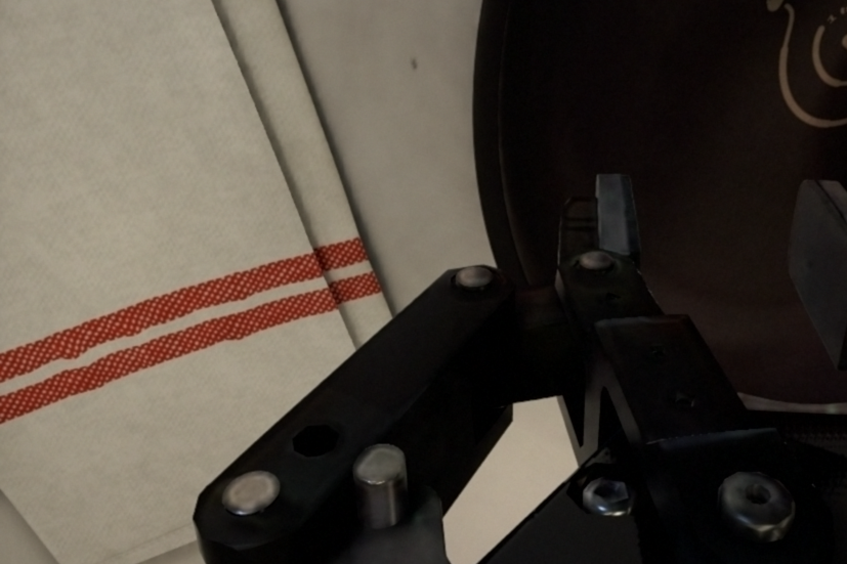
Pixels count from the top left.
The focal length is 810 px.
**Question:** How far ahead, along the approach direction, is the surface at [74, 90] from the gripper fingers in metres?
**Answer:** 0.061

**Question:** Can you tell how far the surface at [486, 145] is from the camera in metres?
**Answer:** 0.213

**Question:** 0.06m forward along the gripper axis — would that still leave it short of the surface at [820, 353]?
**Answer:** yep

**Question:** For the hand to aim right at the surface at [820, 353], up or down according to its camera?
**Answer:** down

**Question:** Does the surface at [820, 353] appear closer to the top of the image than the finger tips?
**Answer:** nope

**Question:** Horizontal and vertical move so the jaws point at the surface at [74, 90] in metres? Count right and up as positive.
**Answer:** -0.168, +0.007

